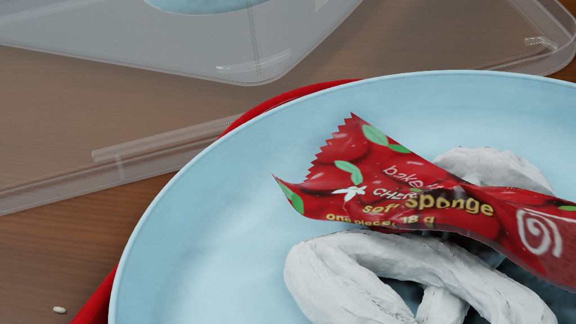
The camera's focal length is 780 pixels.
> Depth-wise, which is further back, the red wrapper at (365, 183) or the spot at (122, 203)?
spot at (122, 203)
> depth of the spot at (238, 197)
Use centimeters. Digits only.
27.4
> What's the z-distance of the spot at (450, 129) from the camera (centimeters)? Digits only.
28.9
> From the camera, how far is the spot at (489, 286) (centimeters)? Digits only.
20.3
